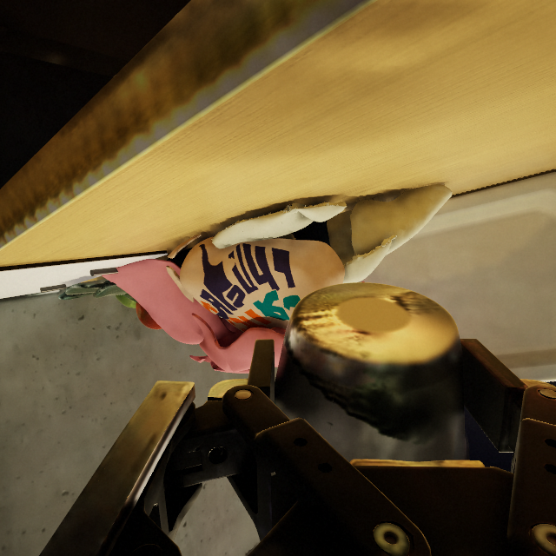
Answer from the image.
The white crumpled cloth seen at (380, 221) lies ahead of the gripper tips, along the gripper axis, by 10.5 inches.
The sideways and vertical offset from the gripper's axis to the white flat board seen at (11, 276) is 11.9 inches to the left and 1.4 inches down.
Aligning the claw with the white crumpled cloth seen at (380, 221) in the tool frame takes 2.5 inches to the right and 0.6 inches up.
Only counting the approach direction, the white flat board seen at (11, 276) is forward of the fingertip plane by 9.2 inches.
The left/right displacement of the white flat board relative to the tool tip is 11.9 inches to the left.
